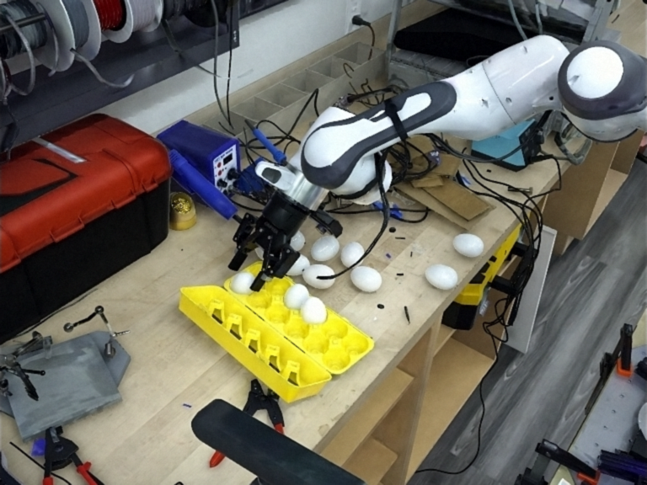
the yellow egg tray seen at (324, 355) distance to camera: 111.0 cm
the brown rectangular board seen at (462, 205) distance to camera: 143.7 cm
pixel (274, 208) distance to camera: 115.4 cm
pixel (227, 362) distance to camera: 111.7 cm
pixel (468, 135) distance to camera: 100.7 cm
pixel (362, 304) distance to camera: 123.8 cm
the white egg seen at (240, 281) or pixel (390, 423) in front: The white egg seen at (240, 281)
